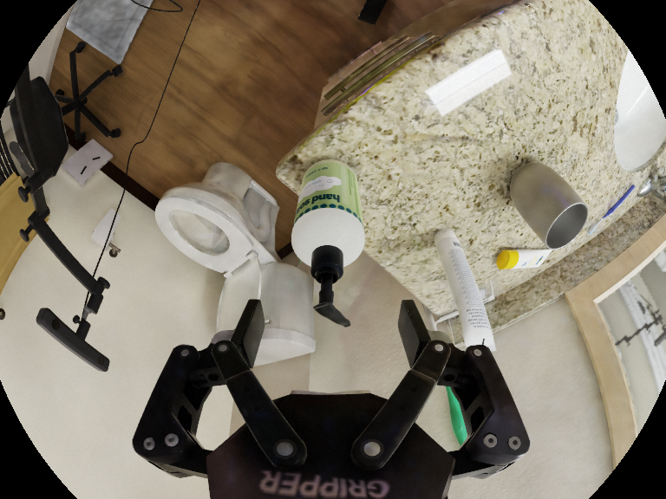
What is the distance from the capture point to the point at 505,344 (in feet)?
1.482

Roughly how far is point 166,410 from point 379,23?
115.0 cm

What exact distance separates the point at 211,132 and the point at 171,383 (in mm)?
1229

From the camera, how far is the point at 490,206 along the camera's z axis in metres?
0.323

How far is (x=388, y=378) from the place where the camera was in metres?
0.622

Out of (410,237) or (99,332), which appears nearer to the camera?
(410,237)

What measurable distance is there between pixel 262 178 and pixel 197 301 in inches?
29.97

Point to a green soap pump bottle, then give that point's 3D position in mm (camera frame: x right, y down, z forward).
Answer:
(334, 189), at (1, -56, 225)

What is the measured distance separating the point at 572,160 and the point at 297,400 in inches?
18.74

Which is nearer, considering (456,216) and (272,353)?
(456,216)

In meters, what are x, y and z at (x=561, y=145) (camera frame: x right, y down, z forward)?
(0.341, -0.156, 0.230)

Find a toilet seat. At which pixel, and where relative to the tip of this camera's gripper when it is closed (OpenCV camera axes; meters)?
(237, 246), offset (-0.392, -0.045, 0.806)

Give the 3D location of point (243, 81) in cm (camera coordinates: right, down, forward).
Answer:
(-38.5, -72.3, 83.5)

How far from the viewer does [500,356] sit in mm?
444

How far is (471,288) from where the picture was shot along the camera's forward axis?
27.8 centimetres

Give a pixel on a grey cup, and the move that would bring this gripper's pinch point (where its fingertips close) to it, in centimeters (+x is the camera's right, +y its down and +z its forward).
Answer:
(537, 206), offset (25.1, -8.5, 7.1)

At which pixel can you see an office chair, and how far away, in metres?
(101, 128), 0.781 metres

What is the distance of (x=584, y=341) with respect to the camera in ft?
0.987

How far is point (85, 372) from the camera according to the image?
0.552m

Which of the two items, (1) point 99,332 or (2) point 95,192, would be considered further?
(2) point 95,192

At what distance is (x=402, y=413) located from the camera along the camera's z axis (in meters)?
0.066
